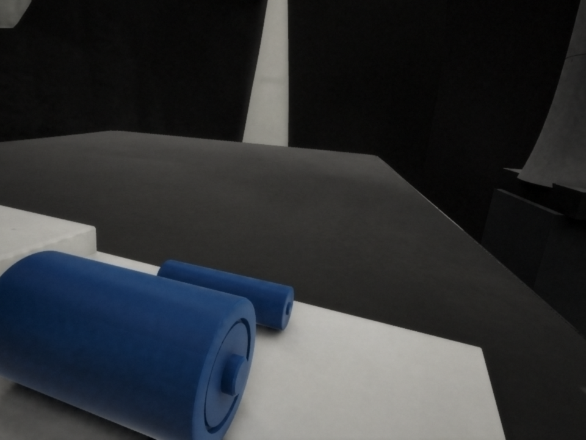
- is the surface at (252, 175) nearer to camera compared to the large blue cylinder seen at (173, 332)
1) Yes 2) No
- 2
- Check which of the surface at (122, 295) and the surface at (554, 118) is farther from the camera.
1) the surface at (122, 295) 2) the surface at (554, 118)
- 2
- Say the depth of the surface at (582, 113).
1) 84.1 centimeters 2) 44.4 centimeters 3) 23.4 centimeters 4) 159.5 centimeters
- 2
